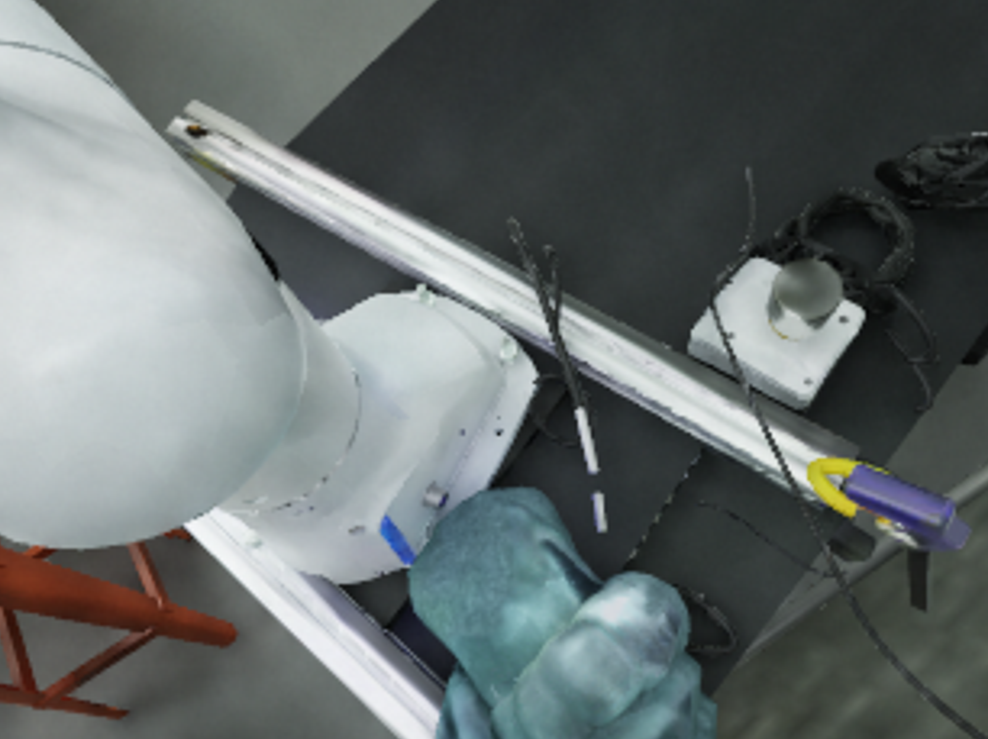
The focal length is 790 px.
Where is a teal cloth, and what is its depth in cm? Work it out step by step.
Location: (518, 605)
Opposite edges: (442, 704), (696, 663)
Apparent span = √((696 - 442)² + (704 - 663)²) = 257 px
Physical span ≈ 14.8 cm
Distance = focal length × physical span / apparent span = 790 × 14.8 / 257 = 45.5 cm
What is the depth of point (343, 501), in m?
0.44
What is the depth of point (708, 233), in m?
0.61
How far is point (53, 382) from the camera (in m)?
0.18
